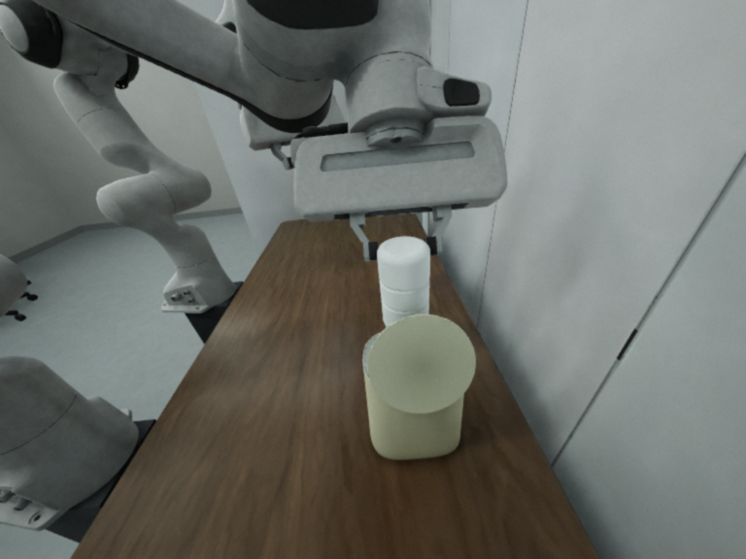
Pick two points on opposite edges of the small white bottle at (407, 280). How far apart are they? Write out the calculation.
Real span ≈ 4.7 cm
Opposite edges: (379, 283), (429, 278)
Span in the image = √((429 − 379)² + (283 − 278)²) = 50 px
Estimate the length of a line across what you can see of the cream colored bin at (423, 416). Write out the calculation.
Real span ≈ 11.5 cm
Opposite edges: (365, 386), (469, 386)
Span in the image = 469 − 365 = 104 px
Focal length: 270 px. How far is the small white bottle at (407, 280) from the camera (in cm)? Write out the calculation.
Depth = focal length × real span ÷ span in the image = 270 × 4.7 ÷ 50 = 25.4 cm
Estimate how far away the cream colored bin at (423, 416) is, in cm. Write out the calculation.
Depth = focal length × real span ÷ span in the image = 270 × 11.5 ÷ 104 = 29.9 cm
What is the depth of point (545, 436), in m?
0.47
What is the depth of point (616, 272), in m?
0.30
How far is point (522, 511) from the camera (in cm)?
31.0
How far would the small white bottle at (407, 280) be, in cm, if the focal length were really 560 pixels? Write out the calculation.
Depth = focal length × real span ÷ span in the image = 560 × 4.7 ÷ 50 = 52.6 cm
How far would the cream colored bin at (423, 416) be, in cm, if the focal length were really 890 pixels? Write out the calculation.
Depth = focal length × real span ÷ span in the image = 890 × 11.5 ÷ 104 = 98.4 cm
